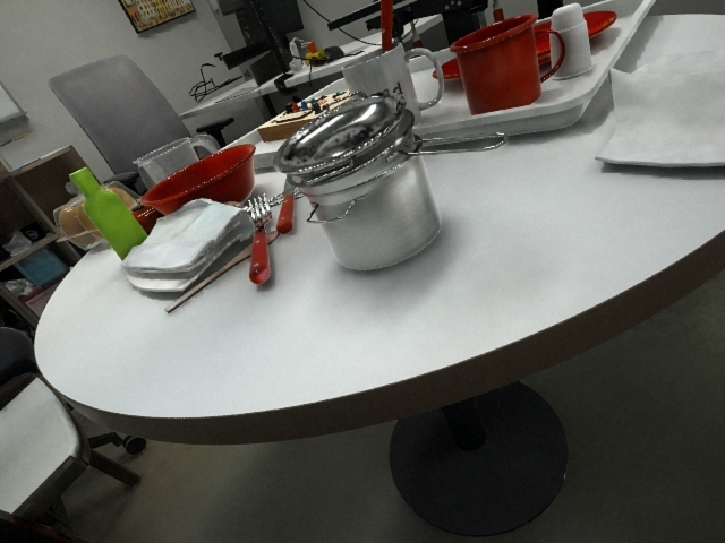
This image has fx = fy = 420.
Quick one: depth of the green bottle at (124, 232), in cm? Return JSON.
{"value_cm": 49.7}

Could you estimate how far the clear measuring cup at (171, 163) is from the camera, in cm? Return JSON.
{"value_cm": 60.9}

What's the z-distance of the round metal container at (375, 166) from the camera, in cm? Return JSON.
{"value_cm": 26.3}

